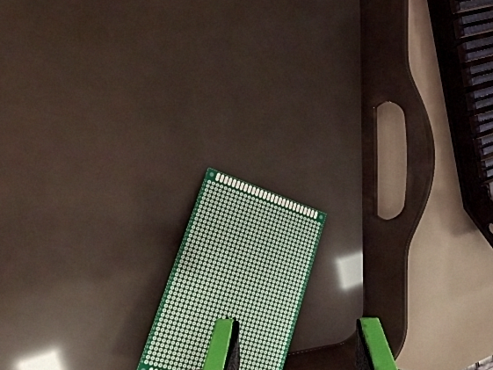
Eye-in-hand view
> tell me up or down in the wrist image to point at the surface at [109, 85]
Up
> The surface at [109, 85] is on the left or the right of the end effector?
Left
